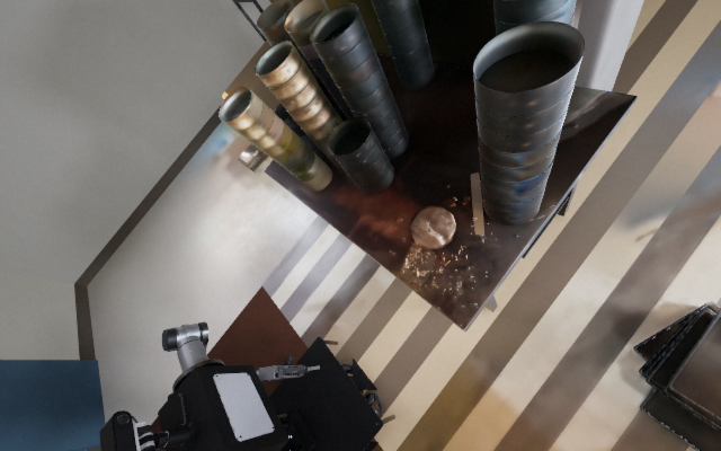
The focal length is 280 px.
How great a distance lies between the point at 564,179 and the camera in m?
0.809

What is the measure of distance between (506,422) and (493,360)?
0.246m

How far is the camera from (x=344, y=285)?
187.2 cm

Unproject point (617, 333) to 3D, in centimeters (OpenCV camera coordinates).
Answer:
(109.2, 45.6, 117.9)

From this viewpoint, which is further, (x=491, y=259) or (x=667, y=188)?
(x=667, y=188)

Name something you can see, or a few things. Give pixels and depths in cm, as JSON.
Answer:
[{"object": "flat beige stick", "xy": [475, 199], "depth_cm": 90.5}]

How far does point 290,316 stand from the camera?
1973 mm

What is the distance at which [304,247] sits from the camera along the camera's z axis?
7.106 ft

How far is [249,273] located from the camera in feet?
7.645

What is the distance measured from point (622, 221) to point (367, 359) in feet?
4.820

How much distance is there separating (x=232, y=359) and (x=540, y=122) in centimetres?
232.9

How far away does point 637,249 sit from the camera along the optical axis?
4.127 ft

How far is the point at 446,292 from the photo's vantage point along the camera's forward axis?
83.4cm

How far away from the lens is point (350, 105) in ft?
3.070

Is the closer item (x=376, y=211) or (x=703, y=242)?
(x=376, y=211)

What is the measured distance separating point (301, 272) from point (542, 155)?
180.4 centimetres

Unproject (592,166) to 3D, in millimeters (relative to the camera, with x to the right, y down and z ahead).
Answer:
(1229, -314, 1476)

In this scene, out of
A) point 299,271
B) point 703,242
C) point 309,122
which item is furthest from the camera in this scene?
point 299,271
